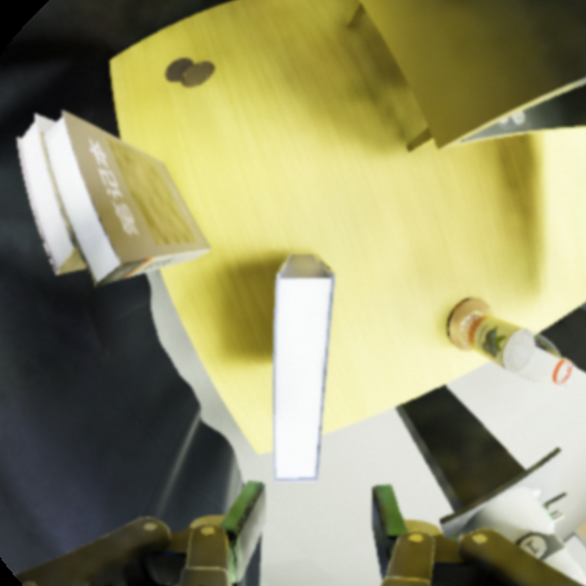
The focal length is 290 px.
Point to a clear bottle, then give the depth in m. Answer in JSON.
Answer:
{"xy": [538, 366], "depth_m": 0.237}

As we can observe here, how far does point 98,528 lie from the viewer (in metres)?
0.433

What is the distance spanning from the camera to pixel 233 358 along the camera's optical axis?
44.5cm

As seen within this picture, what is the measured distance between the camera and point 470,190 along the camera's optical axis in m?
0.387

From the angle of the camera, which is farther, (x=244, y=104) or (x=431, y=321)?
(x=431, y=321)

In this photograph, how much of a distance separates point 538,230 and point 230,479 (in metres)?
1.435

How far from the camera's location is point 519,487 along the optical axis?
0.922 ft

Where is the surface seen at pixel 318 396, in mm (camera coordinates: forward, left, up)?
(190, -16, -71)

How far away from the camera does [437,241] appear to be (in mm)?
405

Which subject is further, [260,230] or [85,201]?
[260,230]

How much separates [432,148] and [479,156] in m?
0.092

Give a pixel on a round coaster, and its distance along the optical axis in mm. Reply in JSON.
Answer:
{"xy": [472, 302], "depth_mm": 411}

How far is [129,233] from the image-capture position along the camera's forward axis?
20.8 cm

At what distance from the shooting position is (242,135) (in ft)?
1.256

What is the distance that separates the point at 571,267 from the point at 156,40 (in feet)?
3.061

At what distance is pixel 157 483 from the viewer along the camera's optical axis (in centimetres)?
73.5

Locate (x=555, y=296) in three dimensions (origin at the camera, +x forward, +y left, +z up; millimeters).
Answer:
(414, -529, 1)

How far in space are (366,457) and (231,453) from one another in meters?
0.718

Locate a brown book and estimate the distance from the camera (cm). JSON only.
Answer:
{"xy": [120, 181], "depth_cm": 22.7}

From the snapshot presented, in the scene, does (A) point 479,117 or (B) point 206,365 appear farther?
(B) point 206,365
